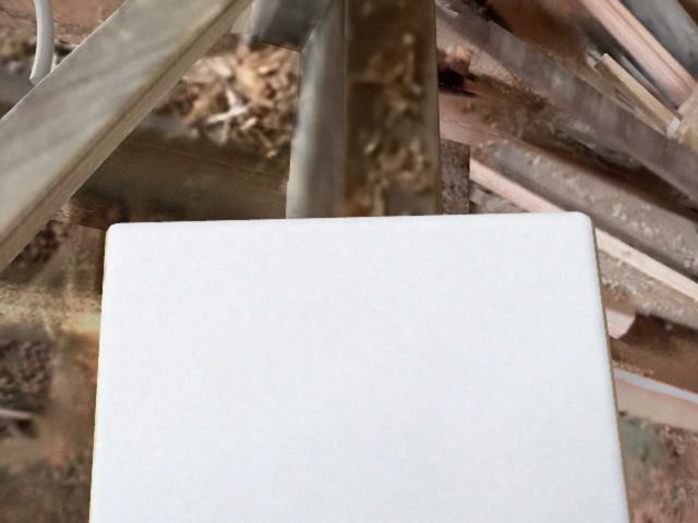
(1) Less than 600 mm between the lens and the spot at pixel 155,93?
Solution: yes
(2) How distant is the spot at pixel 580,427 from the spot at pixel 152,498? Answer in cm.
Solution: 4.0 cm
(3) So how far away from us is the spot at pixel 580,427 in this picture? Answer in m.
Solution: 0.072 m
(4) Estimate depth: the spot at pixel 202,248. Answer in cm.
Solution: 8.0 cm
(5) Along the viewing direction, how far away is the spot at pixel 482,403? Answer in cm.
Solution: 7.4 cm
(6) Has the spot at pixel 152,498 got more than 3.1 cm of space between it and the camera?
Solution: yes
